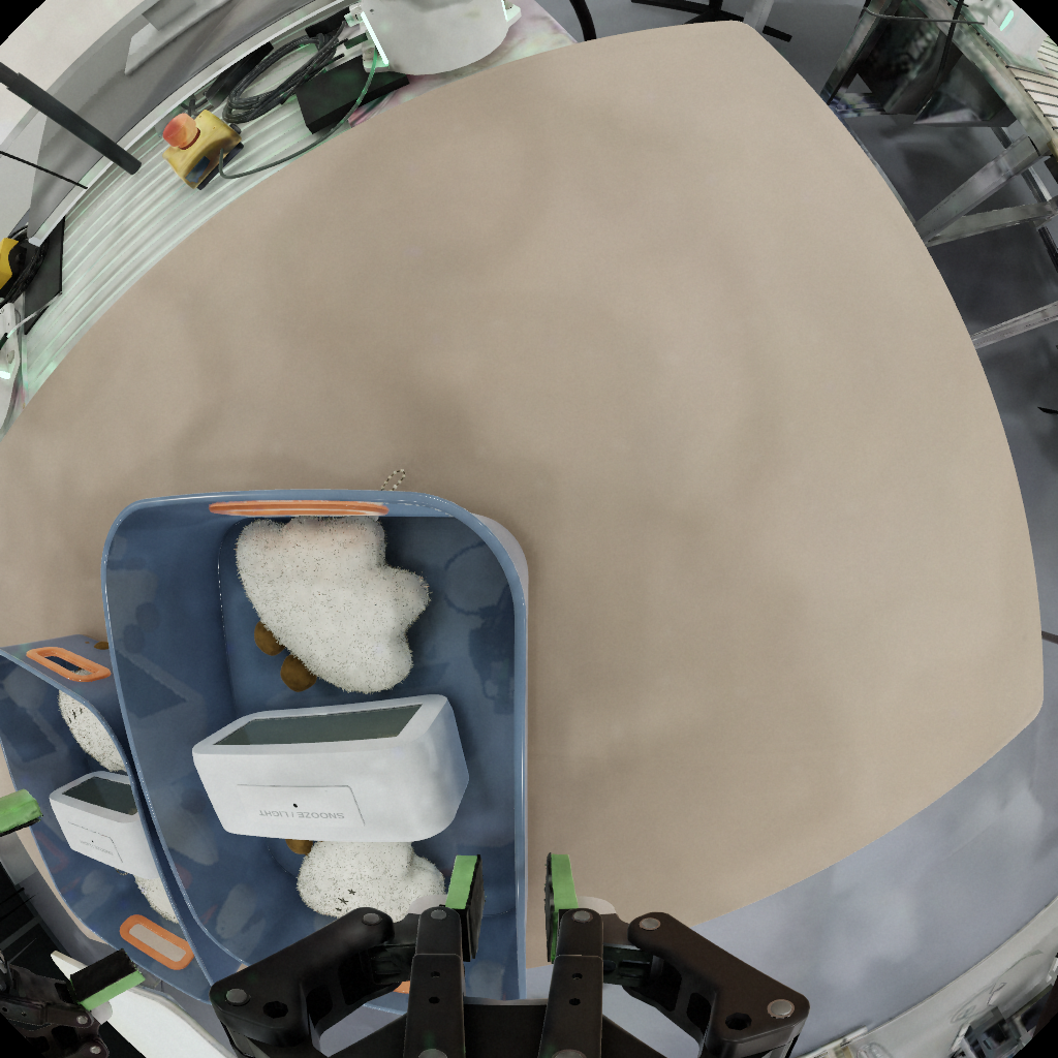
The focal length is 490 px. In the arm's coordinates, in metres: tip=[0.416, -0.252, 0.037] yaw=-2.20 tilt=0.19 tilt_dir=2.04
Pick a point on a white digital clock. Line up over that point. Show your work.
White digital clock: at (395, 743)
Going straight down, the gripper lands at: (516, 861)
Offset right in the image ≈ -0.051 m
Offset up in the image ≈ 0.038 m
Image right, in the arm's axes = (cos(yaw), sin(yaw)) = (cos(-2.20), sin(-2.20)) = (-0.589, -0.808)
Image up, in the arm's axes = (-sin(yaw), cos(yaw)) = (0.808, -0.589)
Move = offset right * image right + offset up * image up = -0.051 * (-0.589, -0.808) + 0.038 * (0.808, -0.589) = (0.061, 0.019) m
Goal = tip + move = (0.416, -0.252) + (0.061, 0.019) = (0.477, -0.233) m
Distance to move = sqrt(0.061^2 + 0.019^2) = 0.064 m
Lined up already (within 0.02 m)? 0.064 >= 0.02, so no
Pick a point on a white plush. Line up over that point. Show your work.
White plush: at (336, 604)
Going straight down, the gripper lands at: (516, 861)
Offset right in the image ≈ -0.082 m
Offset up in the image ≈ 0.091 m
Image right, in the arm's axes = (cos(yaw), sin(yaw)) = (cos(-2.20), sin(-2.20)) = (-0.589, -0.808)
Image up, in the arm's axes = (-sin(yaw), cos(yaw)) = (0.808, -0.589)
Move = offset right * image right + offset up * image up = -0.082 * (-0.589, -0.808) + 0.091 * (0.808, -0.589) = (0.122, 0.013) m
Goal = tip + move = (0.416, -0.252) + (0.122, 0.013) = (0.538, -0.239) m
Distance to move = sqrt(0.122^2 + 0.013^2) = 0.123 m
Lined up already (within 0.02 m)? 0.123 >= 0.02, so no
